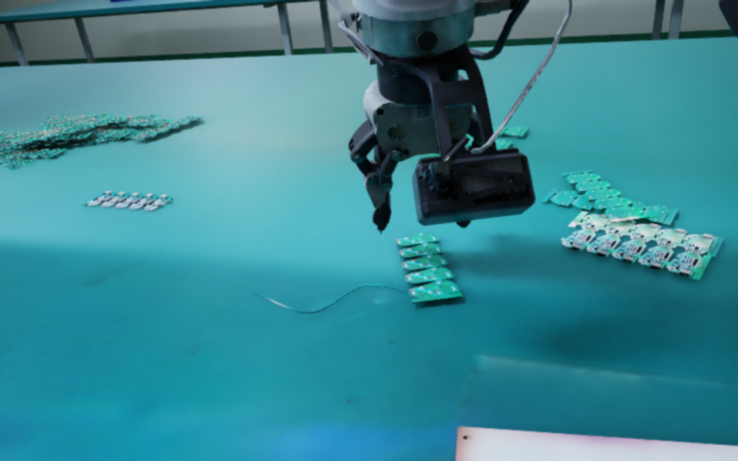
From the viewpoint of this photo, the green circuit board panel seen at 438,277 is 469 millimetres away.
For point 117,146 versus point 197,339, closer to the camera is point 197,339.
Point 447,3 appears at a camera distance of 342 millimetres.
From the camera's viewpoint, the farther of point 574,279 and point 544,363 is point 574,279.
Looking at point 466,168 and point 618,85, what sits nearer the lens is point 466,168.
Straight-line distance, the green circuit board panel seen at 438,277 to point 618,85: 614 millimetres.
